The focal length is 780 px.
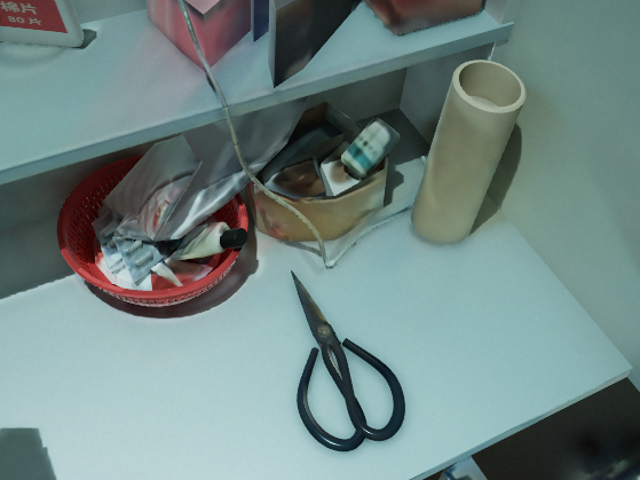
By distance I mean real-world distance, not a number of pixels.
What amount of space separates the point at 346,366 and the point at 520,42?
341mm

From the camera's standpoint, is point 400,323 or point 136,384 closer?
point 136,384

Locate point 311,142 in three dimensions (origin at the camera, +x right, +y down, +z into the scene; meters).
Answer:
(-0.008, -0.098, 0.791)

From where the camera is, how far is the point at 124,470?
64.1 cm

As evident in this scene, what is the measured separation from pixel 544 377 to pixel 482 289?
10.8 centimetres

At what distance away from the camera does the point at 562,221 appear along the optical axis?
763 millimetres

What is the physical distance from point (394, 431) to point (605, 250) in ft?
0.84

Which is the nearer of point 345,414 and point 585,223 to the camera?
point 345,414

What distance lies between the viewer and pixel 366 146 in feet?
2.50

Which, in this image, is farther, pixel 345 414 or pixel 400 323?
pixel 400 323

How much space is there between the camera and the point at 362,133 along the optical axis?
30.33 inches

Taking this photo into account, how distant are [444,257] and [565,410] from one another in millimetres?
959

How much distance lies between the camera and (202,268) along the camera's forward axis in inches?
29.29

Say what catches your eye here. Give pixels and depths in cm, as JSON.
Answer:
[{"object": "black scissors", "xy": [325, 344], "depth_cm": 72.1}, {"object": "blister card", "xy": [137, 251], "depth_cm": 72.7}, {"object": "cream tube", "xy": [195, 241], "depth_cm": 73.4}, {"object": "beige tube", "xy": [496, 91], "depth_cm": 72.3}]

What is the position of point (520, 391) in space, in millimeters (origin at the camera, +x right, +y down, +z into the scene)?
(183, 138, 714)

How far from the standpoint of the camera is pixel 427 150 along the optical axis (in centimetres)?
90.4

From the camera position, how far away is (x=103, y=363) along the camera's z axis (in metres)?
0.70

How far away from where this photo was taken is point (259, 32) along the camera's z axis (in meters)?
0.68
